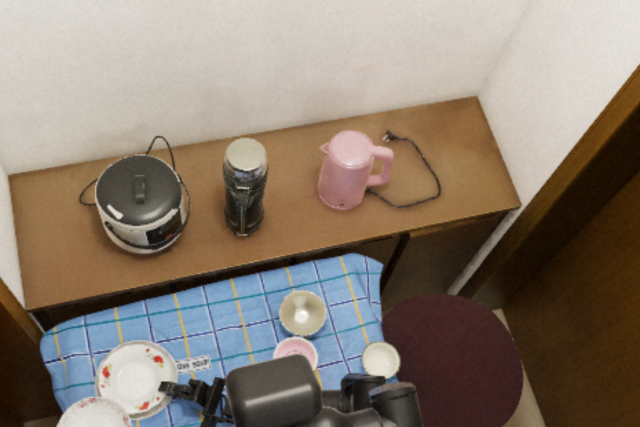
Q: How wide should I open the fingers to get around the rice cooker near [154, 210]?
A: Best guess: 0.24 m.
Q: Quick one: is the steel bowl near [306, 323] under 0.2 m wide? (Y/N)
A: Y
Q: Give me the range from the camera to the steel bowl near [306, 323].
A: About 1.98 m from the camera.
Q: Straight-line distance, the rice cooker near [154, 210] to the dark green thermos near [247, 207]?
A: Roughly 0.24 m in a straight line.
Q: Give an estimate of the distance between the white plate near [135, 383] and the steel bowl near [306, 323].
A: Straight line: 0.48 m.
